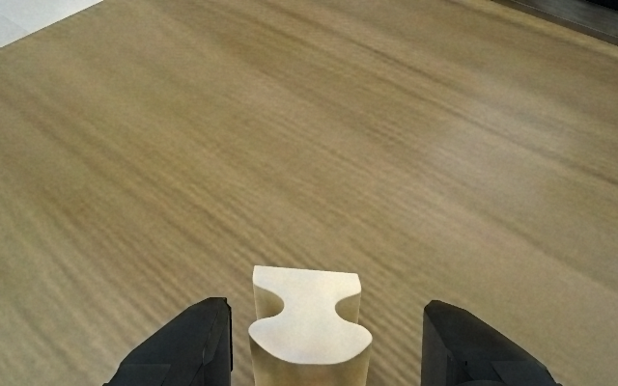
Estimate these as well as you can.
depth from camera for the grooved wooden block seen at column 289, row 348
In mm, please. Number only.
132
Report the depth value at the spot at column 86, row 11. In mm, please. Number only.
339
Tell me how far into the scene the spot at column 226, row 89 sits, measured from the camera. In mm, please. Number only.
285
